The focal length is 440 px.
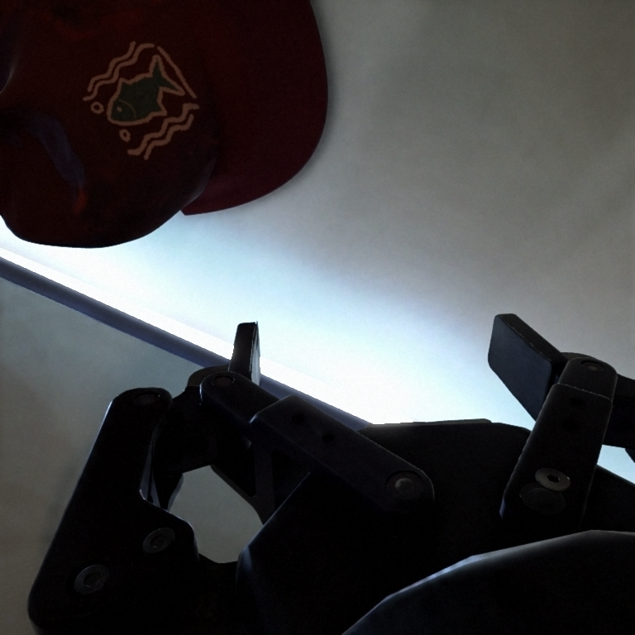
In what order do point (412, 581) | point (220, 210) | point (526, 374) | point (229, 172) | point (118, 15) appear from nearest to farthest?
point (412, 581) < point (526, 374) < point (118, 15) < point (229, 172) < point (220, 210)

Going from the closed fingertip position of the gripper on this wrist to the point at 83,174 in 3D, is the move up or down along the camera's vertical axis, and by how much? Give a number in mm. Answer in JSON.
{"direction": "up", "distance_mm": 91}

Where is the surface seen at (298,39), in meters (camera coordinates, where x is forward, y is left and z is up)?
(0.273, 0.011, 0.171)

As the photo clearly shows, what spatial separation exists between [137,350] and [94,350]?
3.1 centimetres

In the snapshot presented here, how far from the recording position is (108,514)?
0.252ft

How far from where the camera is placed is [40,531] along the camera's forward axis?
0.217 metres

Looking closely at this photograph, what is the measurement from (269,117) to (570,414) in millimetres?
275

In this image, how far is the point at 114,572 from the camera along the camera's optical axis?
67mm

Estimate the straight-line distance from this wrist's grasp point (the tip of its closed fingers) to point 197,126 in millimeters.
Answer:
196

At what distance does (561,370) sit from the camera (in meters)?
0.130

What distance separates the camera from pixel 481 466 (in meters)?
0.088

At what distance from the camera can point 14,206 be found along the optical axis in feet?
0.973

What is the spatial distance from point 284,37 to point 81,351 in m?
0.255

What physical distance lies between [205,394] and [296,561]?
2.05 inches

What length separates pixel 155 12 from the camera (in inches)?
10.65

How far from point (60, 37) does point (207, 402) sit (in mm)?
271

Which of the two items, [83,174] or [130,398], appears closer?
[130,398]

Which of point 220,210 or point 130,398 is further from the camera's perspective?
point 220,210

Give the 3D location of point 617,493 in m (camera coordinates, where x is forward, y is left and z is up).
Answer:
(0.082, -0.055, -0.032)

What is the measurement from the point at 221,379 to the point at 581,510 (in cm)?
8.3

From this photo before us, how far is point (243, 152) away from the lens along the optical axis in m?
0.316

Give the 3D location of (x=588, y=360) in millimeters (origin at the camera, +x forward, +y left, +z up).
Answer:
(124, -75, -12)

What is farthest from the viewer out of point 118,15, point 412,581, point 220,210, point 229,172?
point 220,210

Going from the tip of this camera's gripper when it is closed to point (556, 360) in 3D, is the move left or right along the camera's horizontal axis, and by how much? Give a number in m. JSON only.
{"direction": "right", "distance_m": 0.049}

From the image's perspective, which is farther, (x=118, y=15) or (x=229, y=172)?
(x=229, y=172)

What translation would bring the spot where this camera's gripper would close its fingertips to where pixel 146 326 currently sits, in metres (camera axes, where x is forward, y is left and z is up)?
(0.192, 0.163, -0.004)

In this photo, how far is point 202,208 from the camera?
1.154 ft
